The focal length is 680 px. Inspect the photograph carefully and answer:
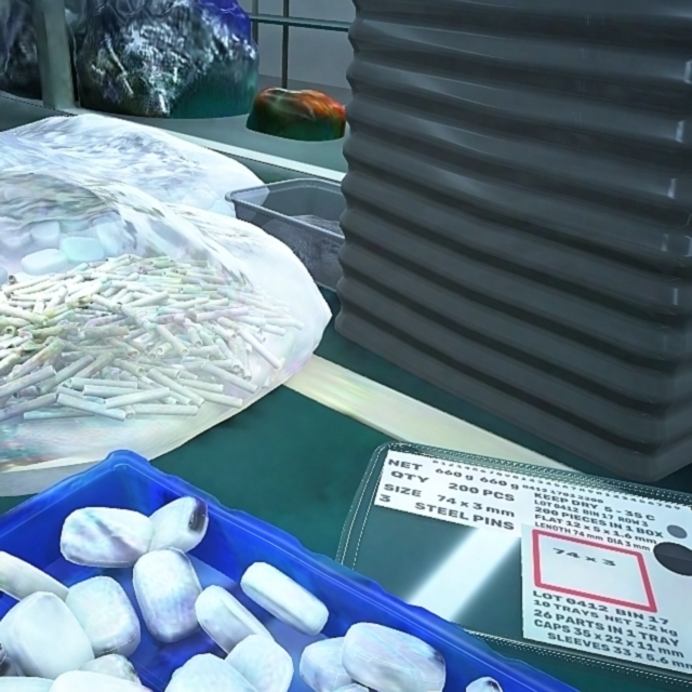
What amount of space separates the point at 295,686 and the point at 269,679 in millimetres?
24

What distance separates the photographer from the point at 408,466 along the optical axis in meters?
0.350

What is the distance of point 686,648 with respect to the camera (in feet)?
0.851

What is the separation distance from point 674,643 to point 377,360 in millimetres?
247

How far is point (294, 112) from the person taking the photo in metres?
1.119

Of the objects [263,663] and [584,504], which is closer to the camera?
[263,663]

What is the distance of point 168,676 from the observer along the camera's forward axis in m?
0.237

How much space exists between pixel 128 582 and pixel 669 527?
24.5cm

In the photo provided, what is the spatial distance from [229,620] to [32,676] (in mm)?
62

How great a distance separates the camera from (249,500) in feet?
1.063

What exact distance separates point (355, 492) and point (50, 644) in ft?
0.503

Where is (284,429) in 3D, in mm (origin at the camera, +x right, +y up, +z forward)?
(-34, -46, 378)

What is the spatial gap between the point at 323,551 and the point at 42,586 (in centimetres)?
11.3

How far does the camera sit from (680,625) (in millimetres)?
269

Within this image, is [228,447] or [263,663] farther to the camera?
[228,447]

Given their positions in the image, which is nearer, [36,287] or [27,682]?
[27,682]

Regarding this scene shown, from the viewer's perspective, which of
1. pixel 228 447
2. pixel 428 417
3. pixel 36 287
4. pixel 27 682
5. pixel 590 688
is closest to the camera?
pixel 27 682

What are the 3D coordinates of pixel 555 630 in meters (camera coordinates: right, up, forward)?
(0.080, -0.110, 0.263)

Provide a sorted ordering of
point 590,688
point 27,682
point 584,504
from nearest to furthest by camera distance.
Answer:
point 27,682 < point 590,688 < point 584,504

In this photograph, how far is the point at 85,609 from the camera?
0.245m

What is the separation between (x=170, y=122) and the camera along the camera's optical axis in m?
1.200

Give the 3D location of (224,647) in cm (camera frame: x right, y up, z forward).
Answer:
(-4.0, -10.0, 22.7)

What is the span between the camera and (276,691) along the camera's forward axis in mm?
216
